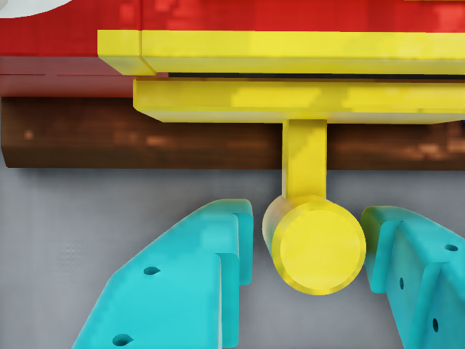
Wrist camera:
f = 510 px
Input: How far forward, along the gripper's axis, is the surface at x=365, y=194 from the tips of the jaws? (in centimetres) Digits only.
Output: 1.6
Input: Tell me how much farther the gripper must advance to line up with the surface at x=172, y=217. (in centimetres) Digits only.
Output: 1.4
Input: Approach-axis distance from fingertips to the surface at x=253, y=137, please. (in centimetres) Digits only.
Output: 1.5
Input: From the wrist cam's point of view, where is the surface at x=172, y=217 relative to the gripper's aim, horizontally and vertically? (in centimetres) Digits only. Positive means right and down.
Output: -1.4, 0.9
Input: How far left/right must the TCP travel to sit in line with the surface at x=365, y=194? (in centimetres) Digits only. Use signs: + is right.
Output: 2.1
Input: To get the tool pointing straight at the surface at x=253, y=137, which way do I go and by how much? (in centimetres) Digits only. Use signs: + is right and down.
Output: 0.1, -0.6
